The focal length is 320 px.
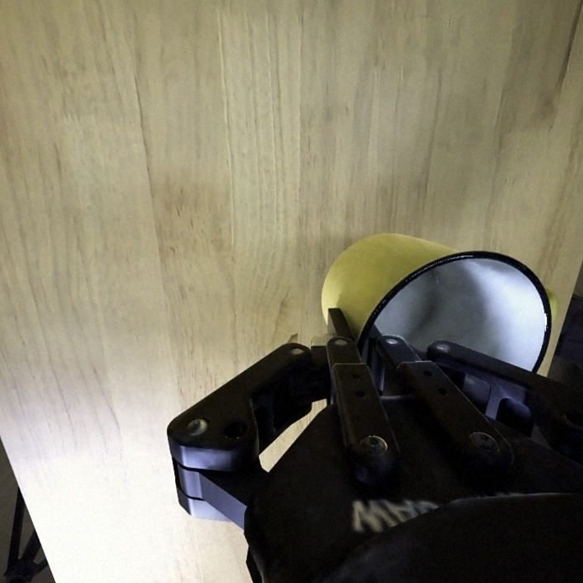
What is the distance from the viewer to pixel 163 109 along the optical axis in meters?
0.201

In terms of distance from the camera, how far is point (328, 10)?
19.7 cm

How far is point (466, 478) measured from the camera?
70 millimetres

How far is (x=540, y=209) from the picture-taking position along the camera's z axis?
0.267m

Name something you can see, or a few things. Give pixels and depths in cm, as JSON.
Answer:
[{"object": "light tripod", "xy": [20, 576], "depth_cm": 64.9}]

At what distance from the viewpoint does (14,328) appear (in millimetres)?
231

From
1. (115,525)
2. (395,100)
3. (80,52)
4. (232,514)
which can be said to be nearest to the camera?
(232,514)

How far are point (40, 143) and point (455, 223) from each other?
297mm

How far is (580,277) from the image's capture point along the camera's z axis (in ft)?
3.813

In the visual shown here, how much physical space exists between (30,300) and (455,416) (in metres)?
0.269

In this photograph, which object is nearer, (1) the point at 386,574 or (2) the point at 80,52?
(1) the point at 386,574

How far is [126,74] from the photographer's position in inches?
7.56

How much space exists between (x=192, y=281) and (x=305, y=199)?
4.09 inches

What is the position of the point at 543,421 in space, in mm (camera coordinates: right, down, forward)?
(73, 37, 90)

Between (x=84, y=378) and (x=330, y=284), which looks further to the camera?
(x=84, y=378)

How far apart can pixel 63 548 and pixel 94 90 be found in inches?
15.40

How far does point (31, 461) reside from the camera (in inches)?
10.58

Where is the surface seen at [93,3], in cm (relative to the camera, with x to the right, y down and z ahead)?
(-11.1, -16.1, 17.9)
